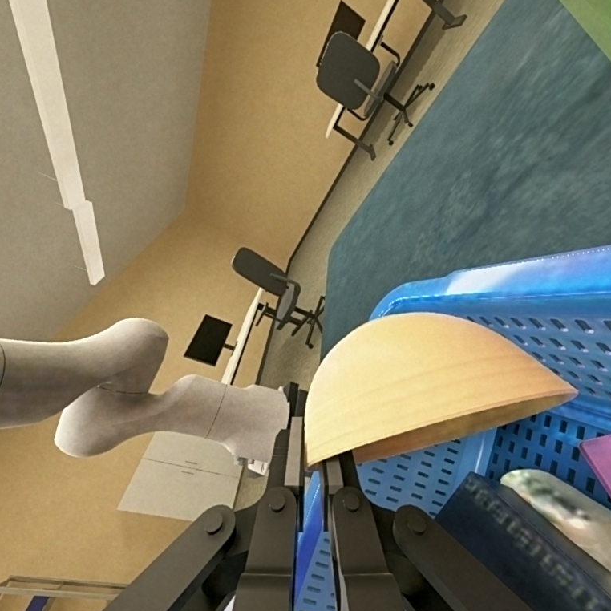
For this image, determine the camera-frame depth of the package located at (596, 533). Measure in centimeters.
10.5
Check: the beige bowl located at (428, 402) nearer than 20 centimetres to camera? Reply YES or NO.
YES
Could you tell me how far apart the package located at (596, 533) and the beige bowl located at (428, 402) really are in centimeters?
12.1
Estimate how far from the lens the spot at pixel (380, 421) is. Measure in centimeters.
7.4
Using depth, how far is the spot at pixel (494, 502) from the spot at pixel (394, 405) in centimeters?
9.7
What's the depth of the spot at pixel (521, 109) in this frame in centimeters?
27.7
